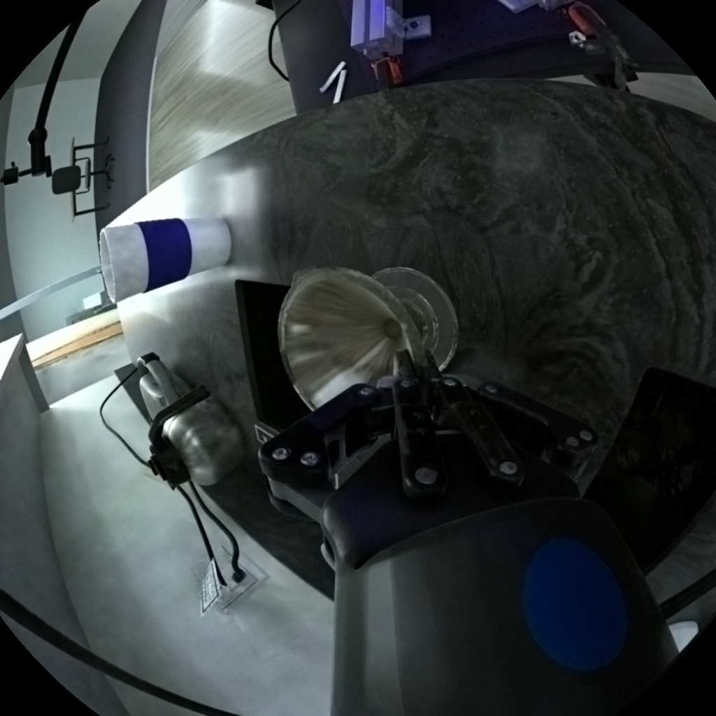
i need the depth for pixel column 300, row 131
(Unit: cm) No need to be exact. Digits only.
23

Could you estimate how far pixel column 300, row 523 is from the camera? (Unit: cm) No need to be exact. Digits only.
50

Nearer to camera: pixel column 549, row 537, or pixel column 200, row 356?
pixel column 549, row 537

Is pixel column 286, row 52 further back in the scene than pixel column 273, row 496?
yep

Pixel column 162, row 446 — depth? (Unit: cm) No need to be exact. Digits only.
44

